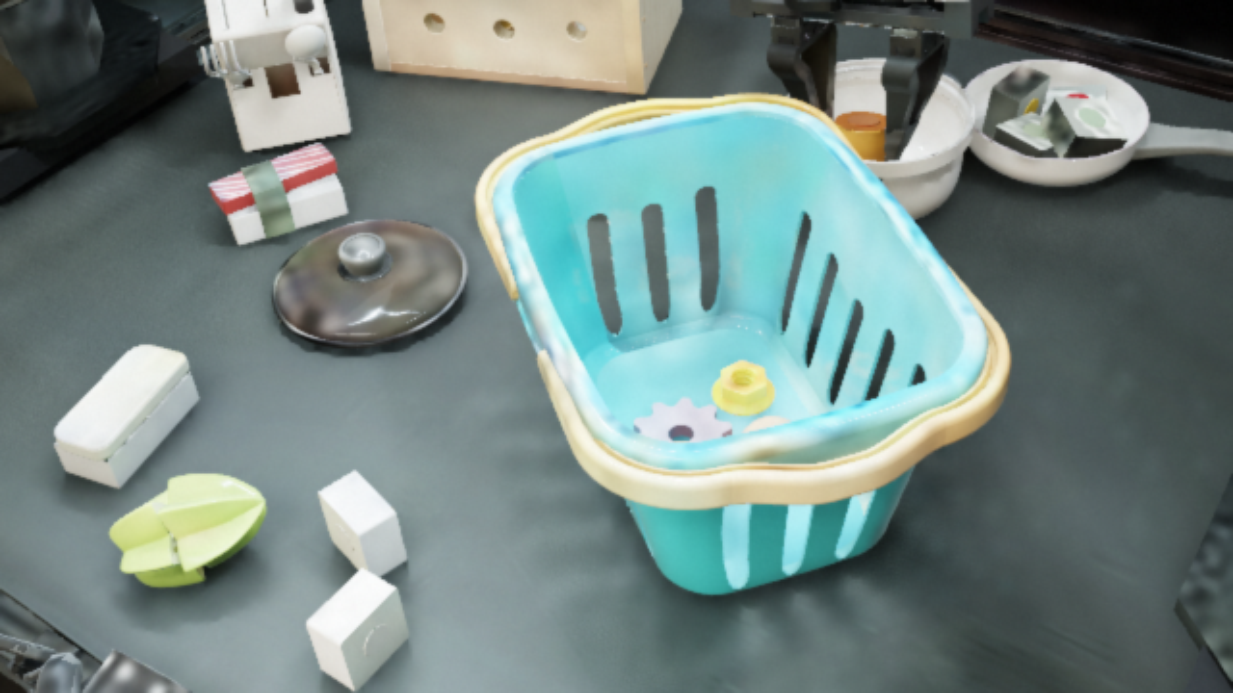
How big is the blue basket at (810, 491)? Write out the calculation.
Real span ~ 26.6 cm
Edges: (580, 119), (888, 524)
Span in the image = sqrt((888 - 580)**2 + (524 - 119)**2) = 509 px
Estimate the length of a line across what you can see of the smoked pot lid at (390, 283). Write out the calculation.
Real span ~ 11.6 cm
Edges: (273, 283), (465, 283)
Span in the image = 465 - 273 = 192 px
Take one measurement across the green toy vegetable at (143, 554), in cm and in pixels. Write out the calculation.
Real span ~ 3.0 cm
Edges: (119, 566), (177, 539)
Span in the image = sqrt((177 - 119)**2 + (566 - 539)**2) = 64 px
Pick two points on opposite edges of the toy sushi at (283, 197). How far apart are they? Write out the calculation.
Real span ~ 4.1 cm
Edges: (275, 167), (292, 230)
Span in the image = sqrt((292 - 275)**2 + (230 - 167)**2) = 65 px
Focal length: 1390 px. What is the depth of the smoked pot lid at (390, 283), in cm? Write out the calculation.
Depth = focal length * real span / span in the image = 1390 * 11.6 / 192 = 84.0 cm
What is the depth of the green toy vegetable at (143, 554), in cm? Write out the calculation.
Depth = focal length * real span / span in the image = 1390 * 3.0 / 64 = 65.2 cm
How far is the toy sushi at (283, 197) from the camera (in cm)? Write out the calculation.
Depth = focal length * real span / span in the image = 1390 * 4.1 / 65 = 87.7 cm
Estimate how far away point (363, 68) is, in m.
1.035
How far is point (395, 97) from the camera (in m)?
1.003
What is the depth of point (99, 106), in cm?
94.0
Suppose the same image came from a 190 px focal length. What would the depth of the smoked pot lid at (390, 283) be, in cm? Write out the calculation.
Depth = focal length * real span / span in the image = 190 * 11.6 / 192 = 11.5 cm
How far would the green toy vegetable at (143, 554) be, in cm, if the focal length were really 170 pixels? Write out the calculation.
Depth = focal length * real span / span in the image = 170 * 3.0 / 64 = 8.0 cm
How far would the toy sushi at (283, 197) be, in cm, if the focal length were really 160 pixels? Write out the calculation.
Depth = focal length * real span / span in the image = 160 * 4.1 / 65 = 10.1 cm
